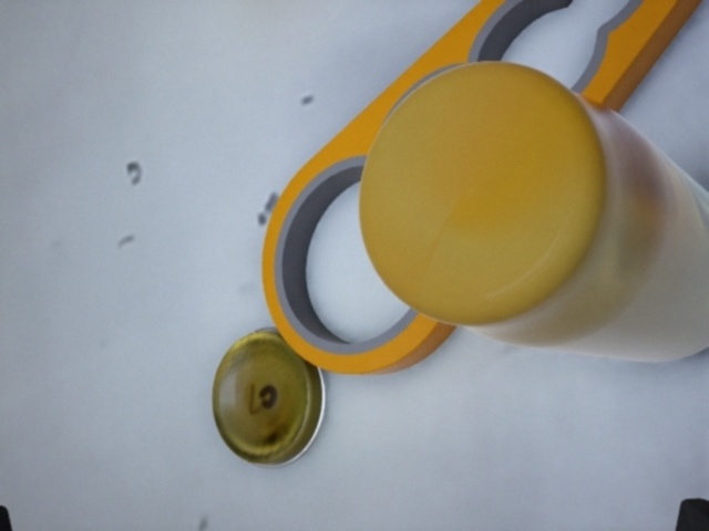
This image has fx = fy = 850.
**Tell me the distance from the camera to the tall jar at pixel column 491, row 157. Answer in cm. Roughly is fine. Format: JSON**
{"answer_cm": 16}

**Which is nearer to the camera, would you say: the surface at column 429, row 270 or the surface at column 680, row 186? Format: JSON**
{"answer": "surface at column 429, row 270"}

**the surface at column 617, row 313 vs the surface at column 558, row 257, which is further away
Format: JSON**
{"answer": "surface at column 617, row 313"}

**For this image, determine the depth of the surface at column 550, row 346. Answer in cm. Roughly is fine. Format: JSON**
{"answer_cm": 18}

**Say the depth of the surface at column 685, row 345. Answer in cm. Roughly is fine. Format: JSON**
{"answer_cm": 24}

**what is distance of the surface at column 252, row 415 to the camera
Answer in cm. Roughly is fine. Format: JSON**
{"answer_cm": 36}

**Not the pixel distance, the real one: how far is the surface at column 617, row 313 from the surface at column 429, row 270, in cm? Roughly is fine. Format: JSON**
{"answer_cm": 4}

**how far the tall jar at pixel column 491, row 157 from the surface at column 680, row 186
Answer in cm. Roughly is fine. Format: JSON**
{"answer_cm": 6}

